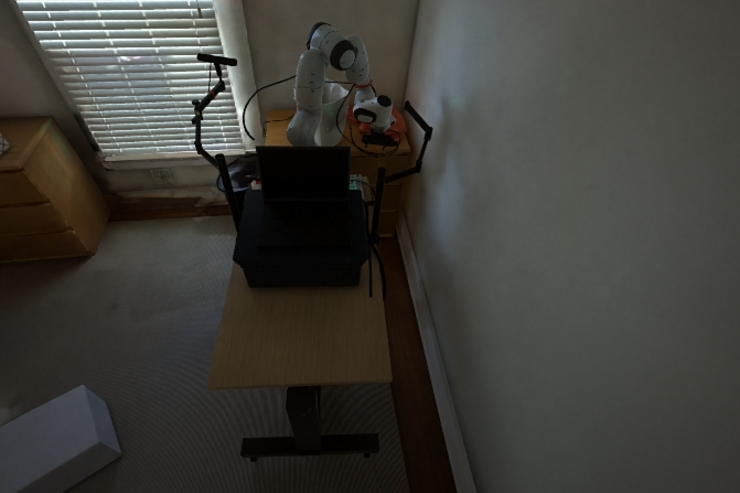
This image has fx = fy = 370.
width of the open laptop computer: 0.35 metres
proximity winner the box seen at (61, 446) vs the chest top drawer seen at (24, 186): the box
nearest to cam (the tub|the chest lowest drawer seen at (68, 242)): the tub
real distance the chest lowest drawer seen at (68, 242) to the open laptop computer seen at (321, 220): 1.87 metres
